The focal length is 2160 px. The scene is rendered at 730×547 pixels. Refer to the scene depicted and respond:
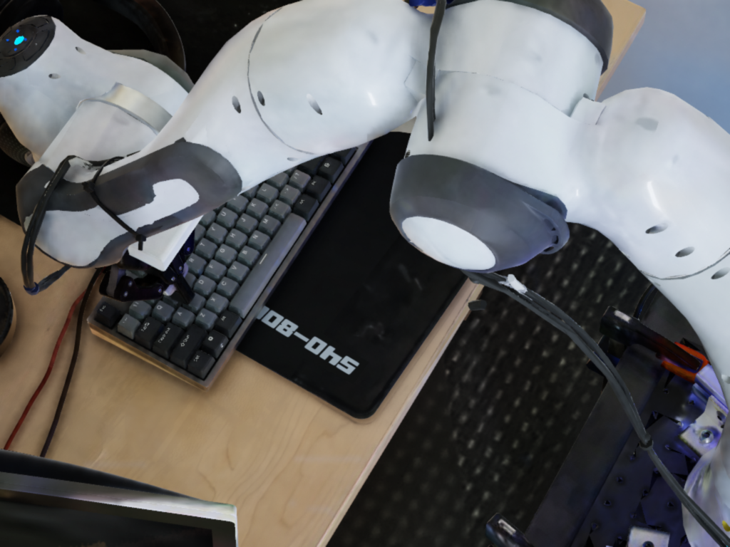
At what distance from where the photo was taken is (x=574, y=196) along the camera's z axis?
142.8 centimetres

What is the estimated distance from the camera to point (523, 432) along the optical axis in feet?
9.21

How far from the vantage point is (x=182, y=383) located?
200.6cm

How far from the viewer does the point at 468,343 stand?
286.7cm

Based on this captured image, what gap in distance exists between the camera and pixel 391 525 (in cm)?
274.7

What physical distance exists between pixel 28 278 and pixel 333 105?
37.9cm

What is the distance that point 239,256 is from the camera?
203.0 centimetres

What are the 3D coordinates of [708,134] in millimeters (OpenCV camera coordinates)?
(227, -92, 1427)

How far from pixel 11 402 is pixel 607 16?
77.7cm

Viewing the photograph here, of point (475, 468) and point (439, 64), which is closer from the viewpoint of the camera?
point (439, 64)

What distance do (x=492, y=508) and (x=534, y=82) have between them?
4.587 ft

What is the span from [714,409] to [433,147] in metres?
0.65

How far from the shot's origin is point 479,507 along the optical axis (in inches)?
108.59

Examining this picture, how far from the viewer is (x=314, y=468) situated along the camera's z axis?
196.5 centimetres

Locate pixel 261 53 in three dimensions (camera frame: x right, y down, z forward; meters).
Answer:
(-0.071, -0.152, 1.496)

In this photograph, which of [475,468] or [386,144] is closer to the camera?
[386,144]

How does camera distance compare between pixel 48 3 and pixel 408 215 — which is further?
pixel 48 3

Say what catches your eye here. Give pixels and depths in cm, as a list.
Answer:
- dark cable (73,365): 200.8 cm
- red cable (38,388): 200.0 cm
